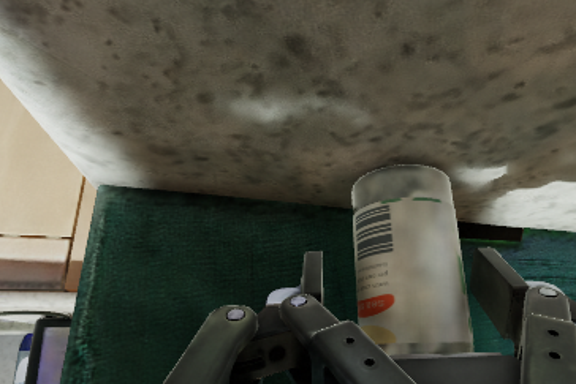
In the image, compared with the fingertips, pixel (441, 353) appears lower.
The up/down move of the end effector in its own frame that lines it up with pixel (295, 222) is 1.1 cm up.
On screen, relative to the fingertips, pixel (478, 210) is higher.
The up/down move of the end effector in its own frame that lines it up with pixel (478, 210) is 0.8 cm up.
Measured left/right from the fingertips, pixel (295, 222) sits 4.6 cm to the left.
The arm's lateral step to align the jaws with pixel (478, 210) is 5.5 cm to the right.
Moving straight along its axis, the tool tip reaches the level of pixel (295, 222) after 2.5 cm.
